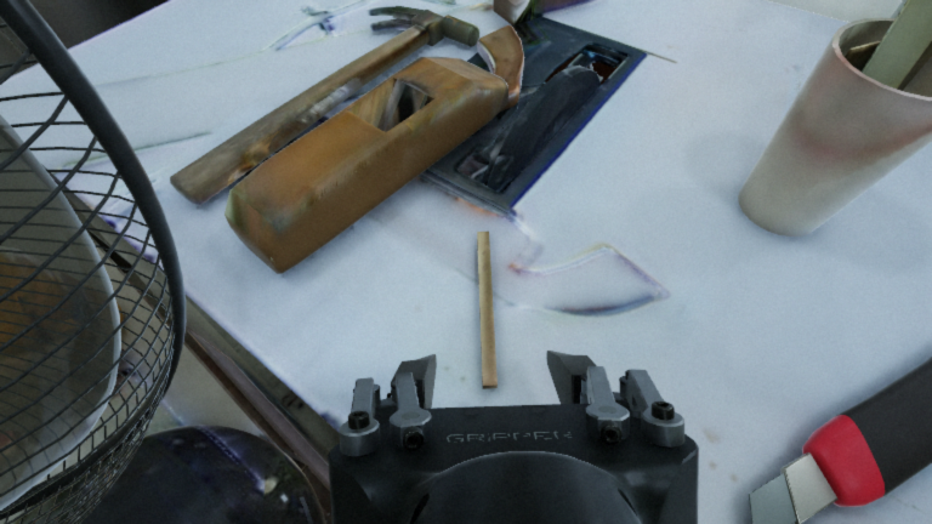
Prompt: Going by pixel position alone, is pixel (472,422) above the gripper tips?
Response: No.

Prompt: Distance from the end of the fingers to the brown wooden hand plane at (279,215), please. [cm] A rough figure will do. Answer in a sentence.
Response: Right now, the brown wooden hand plane at (279,215) is 16 centimetres from the gripper tips.

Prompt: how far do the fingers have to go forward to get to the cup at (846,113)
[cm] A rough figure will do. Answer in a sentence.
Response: Projected onto the approach axis, the distance from the fingertips to the cup at (846,113) comes to 2 centimetres.

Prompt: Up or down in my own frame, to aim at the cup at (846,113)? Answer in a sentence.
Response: In the camera picture, the vertical way to aim at the cup at (846,113) is up.

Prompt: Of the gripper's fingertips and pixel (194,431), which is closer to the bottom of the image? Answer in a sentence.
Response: Pixel (194,431) is nearer the bottom of the image than the gripper's fingertips.

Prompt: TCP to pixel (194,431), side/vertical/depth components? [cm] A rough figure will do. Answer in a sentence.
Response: The end effector reaches pixel (194,431) with its fingertips after moving 27 centimetres left, 13 centimetres down and 18 centimetres forward.

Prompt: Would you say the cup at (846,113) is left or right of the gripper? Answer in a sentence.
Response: For alignment with the cup at (846,113), the direction of travel is right.

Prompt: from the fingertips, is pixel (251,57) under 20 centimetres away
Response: No

